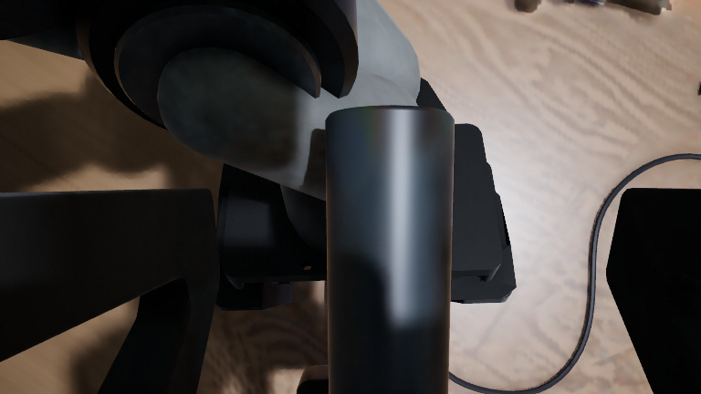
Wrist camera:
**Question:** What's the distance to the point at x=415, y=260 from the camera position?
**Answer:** 94 millimeters

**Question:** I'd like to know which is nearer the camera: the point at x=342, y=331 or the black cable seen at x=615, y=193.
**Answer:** the point at x=342, y=331

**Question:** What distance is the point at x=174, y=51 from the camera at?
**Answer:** 105 millimeters

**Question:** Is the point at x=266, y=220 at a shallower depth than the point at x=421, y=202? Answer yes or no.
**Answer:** no

